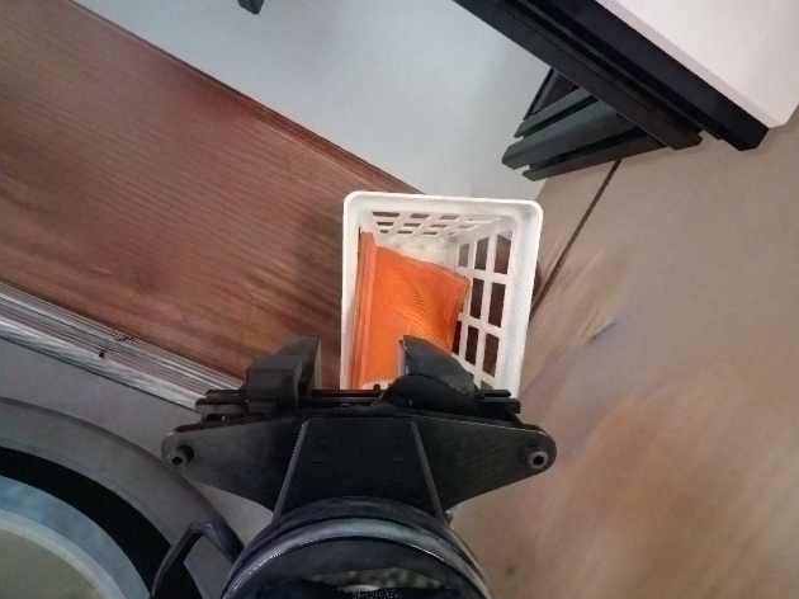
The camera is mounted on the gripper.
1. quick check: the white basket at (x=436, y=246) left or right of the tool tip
right
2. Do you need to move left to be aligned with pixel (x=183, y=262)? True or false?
True
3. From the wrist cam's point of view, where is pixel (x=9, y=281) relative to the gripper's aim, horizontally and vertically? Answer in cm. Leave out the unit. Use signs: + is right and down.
(-22.3, -2.9)
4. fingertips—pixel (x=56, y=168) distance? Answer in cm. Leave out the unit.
22.1
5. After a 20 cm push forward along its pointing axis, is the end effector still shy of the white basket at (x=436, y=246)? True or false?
False
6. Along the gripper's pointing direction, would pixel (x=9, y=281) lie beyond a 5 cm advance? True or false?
True
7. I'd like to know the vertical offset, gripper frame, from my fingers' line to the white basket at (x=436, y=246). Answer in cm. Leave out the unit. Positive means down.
-5.1
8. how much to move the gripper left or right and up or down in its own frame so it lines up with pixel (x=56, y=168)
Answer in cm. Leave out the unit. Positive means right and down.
(-18.4, -9.8)
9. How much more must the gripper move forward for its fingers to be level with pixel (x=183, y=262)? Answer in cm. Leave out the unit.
8.2
